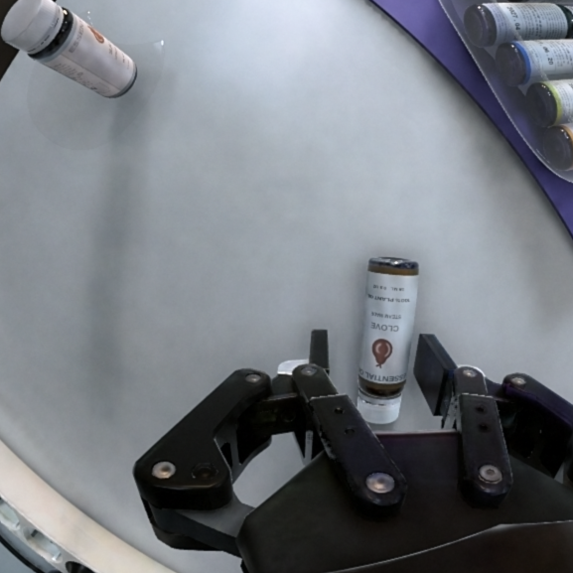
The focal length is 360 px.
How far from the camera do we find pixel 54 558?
191 millimetres

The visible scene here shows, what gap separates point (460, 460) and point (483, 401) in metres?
0.025

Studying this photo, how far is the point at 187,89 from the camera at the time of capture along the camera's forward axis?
0.168 meters

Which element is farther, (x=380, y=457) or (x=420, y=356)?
(x=420, y=356)

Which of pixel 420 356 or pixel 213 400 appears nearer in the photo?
pixel 213 400

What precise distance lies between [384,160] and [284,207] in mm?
54

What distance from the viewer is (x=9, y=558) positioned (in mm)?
264

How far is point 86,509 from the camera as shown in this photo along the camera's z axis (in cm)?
22.2

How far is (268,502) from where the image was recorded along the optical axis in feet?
0.225

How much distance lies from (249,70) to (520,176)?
0.493 feet

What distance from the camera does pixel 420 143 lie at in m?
0.161

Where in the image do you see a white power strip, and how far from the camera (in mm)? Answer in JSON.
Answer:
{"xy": [59, 528], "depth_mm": 195}

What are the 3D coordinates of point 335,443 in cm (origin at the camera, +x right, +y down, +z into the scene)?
(1.1, 3.6, 7.9)

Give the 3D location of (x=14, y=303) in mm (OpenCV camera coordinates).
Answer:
(-184, 9, 198)

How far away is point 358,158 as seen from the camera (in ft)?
0.542

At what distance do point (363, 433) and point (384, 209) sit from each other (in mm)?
116

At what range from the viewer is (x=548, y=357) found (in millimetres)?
169

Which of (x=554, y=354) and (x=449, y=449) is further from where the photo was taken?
(x=554, y=354)
